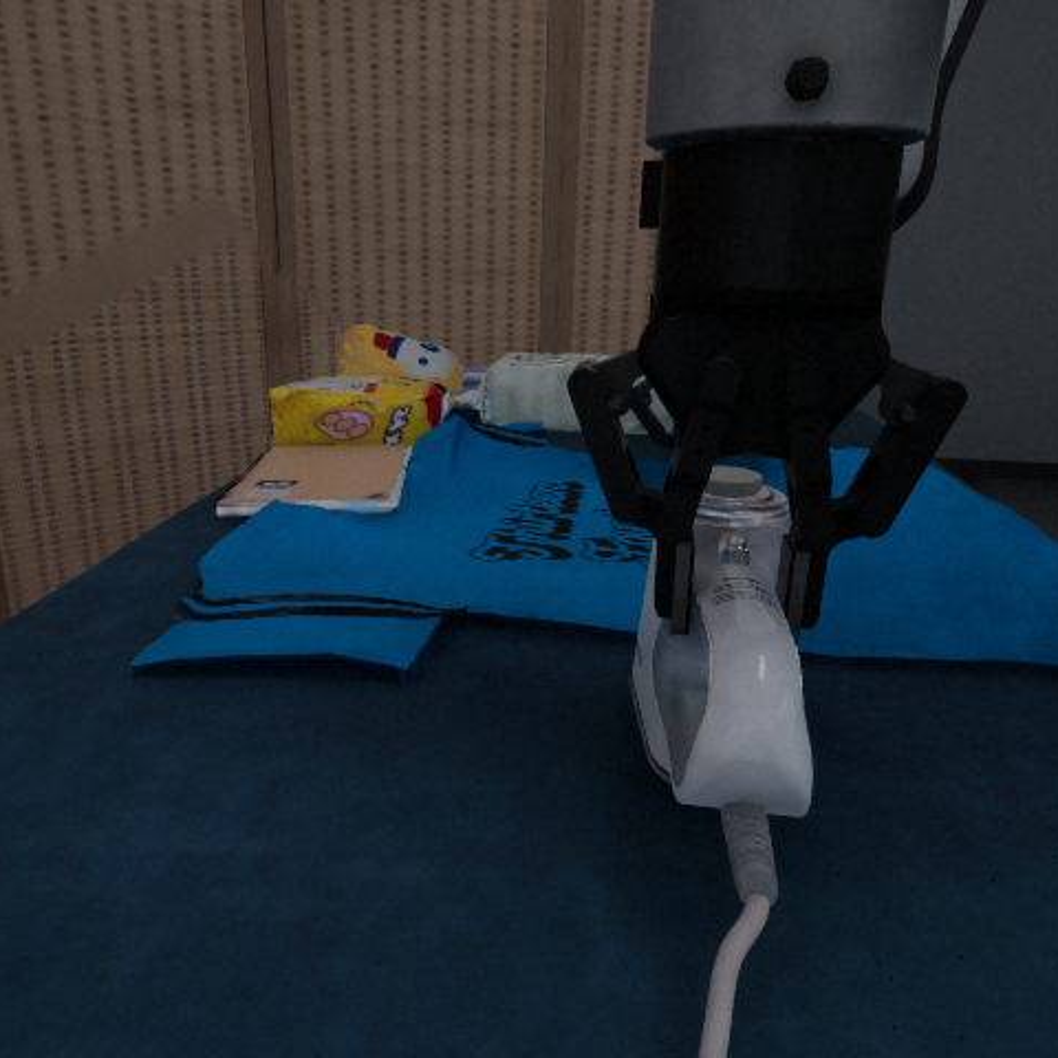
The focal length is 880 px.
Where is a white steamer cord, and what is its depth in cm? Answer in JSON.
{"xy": [732, 946], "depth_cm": 22.3}
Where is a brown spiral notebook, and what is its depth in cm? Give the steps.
Location: (329, 468)
Edge pixels: (235, 481), (405, 478)
Size in pixels = sqrt((405 - 235)**2 + (481 - 478)**2) = 170 px
Real size ~ 15.1 cm
Distance from the camera = focal length * real size / size in pixels = 880 * 15.1 / 170 = 78.2 cm
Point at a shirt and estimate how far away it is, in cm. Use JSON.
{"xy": [263, 600], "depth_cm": 53.4}
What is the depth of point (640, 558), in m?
0.64
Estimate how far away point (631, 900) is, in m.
0.31
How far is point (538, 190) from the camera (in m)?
1.54
